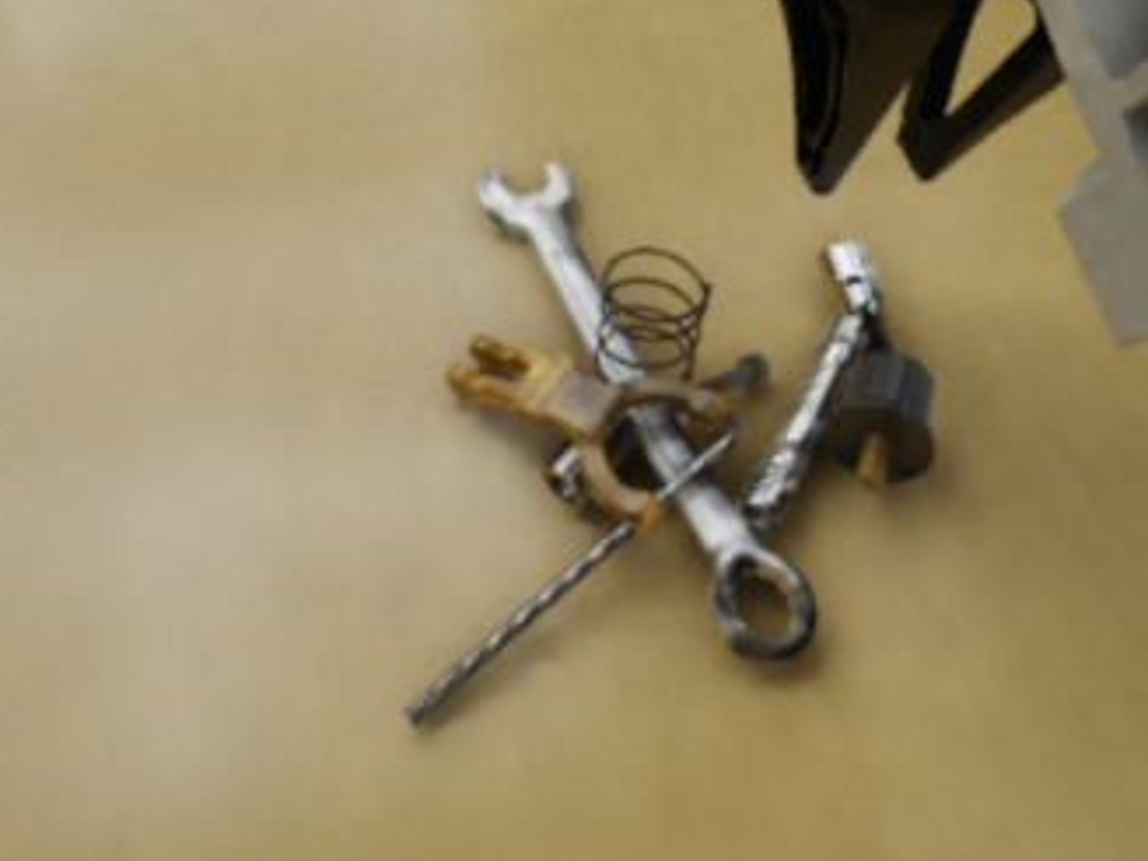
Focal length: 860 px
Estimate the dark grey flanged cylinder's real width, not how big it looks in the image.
Around 26 millimetres across.

